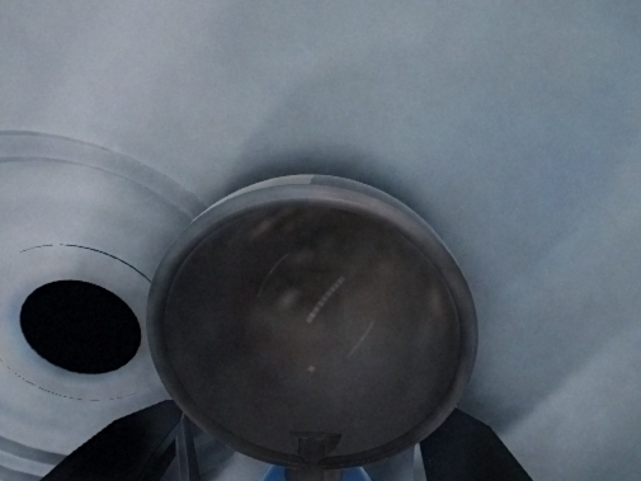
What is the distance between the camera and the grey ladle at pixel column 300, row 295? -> 0.068 m
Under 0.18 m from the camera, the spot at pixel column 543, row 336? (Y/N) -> Y
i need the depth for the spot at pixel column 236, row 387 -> 0.062 m
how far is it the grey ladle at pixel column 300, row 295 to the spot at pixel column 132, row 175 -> 0.029 m
